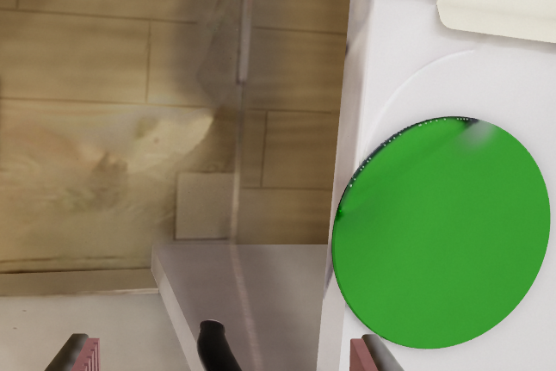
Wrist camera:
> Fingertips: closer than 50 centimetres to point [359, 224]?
Yes
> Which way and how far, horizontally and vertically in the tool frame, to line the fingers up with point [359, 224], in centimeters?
Go 8.3 centimetres right and 2.6 centimetres down.
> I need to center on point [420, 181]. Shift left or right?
right
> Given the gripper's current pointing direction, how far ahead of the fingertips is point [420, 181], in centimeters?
28.0 centimetres from the fingertips.
